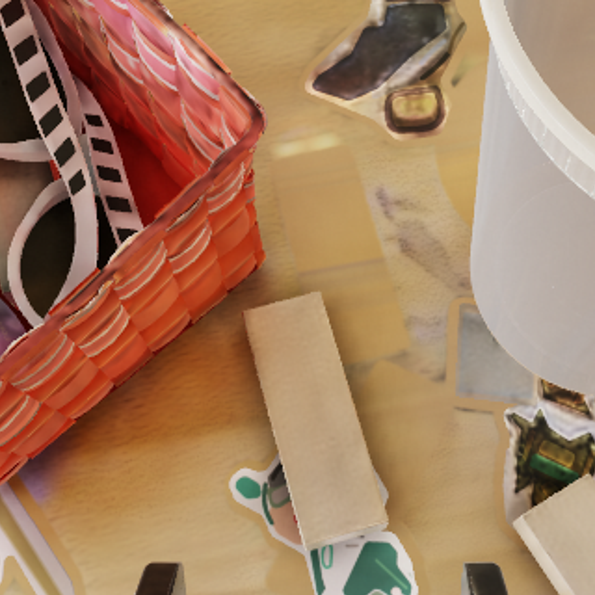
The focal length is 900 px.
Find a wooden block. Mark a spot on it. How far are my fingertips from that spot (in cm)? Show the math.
Where the fingertips would meet: pixel (320, 591), depth ≈ 17.7 cm
Wooden block: pixel (317, 421), depth ≈ 26.4 cm
Forward = object depth - fingertip depth = 26.4 - 17.7 = 8.7 cm
Right of the fingertips ≈ -0.2 cm
Down from the fingertips ≈ -2.7 cm
Straight-line distance = √(forward² + right² + down²) = √(8.7² + (-0.2)² + (-2.7)²) = 9.1 cm
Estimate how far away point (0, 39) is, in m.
0.283
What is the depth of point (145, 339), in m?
0.265
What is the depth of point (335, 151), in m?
0.310
